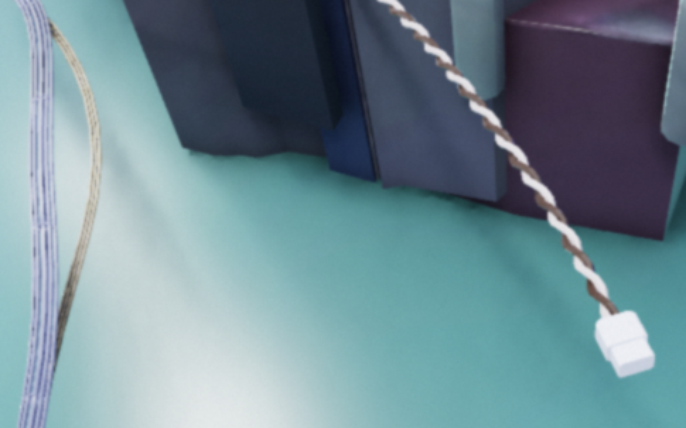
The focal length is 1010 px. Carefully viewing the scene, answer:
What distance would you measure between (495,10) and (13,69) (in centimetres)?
18.8

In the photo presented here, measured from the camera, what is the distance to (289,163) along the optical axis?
290 millimetres

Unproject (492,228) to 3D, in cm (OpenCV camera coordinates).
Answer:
(4.0, 0.4, 26.6)

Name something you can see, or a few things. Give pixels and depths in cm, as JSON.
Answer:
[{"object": "white wire connector", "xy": [627, 352], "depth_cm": 13.7}]

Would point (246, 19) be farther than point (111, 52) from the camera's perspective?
No

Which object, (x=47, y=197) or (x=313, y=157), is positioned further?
(x=313, y=157)

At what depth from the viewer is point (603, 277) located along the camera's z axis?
25.1 centimetres

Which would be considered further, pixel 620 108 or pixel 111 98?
pixel 111 98

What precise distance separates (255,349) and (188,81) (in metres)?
0.075

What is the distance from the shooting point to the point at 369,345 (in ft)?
0.817

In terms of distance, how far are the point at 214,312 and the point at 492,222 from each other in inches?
3.03

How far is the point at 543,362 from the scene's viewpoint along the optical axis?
23.9 centimetres

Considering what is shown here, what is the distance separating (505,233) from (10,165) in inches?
5.90

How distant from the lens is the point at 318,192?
28.2cm

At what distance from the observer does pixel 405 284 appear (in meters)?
0.259

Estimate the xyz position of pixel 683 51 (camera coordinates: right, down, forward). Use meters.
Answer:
(0.066, -0.031, 0.192)

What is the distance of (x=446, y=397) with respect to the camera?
0.778 ft

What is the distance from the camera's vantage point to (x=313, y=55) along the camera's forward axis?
0.235 metres
